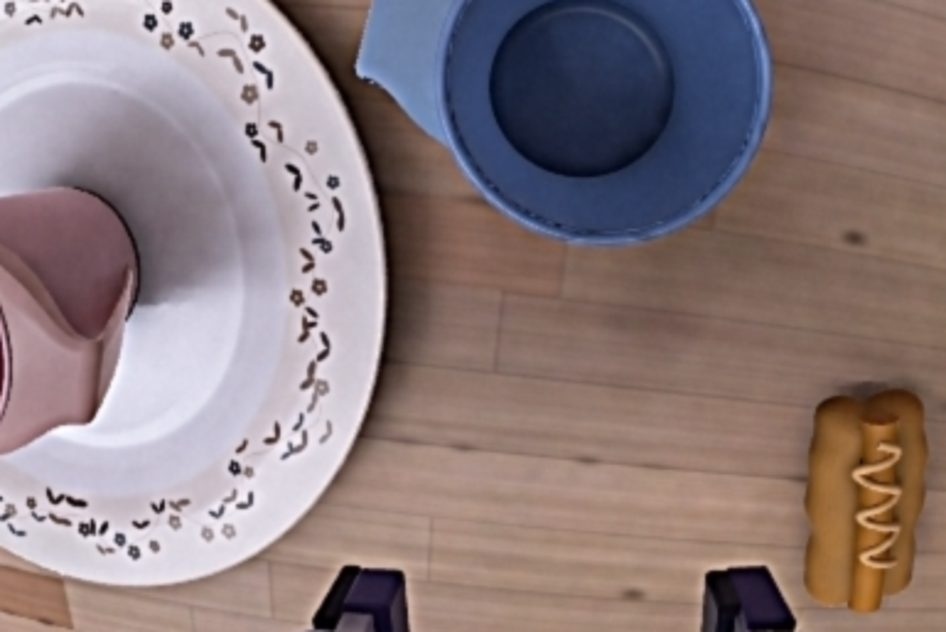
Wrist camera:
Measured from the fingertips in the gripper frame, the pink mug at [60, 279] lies 15.7 centimetres left, 8.6 centimetres up and 3.0 centimetres forward.
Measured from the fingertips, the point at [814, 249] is 17.2 centimetres away.
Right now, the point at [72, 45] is 26.3 centimetres from the gripper tips.
